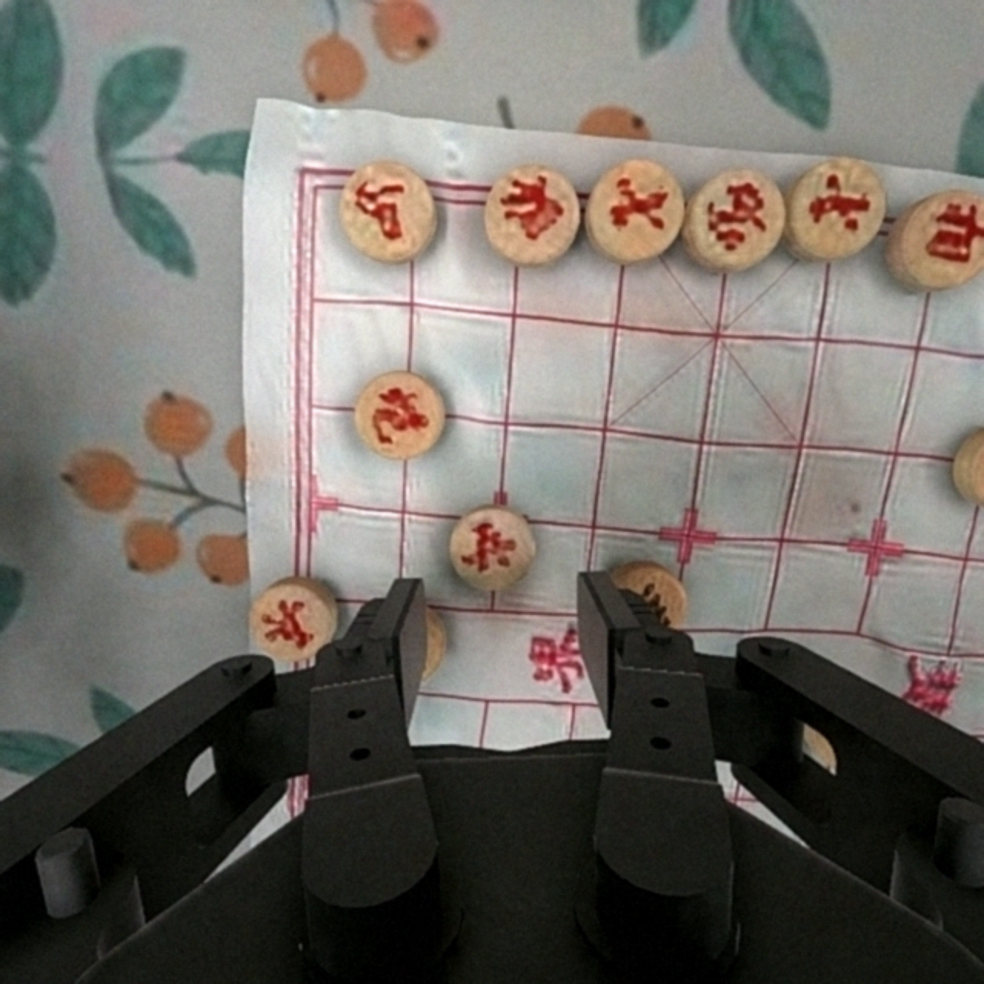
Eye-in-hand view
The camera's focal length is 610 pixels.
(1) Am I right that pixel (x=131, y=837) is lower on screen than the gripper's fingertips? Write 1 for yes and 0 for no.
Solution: 1.
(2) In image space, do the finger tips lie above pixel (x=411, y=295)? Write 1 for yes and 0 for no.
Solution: 0.
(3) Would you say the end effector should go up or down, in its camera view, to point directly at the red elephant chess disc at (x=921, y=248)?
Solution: Up.
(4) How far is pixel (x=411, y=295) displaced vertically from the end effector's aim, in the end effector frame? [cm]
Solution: Up 8.1 cm.
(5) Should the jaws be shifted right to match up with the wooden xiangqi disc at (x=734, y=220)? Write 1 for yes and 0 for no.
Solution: 1
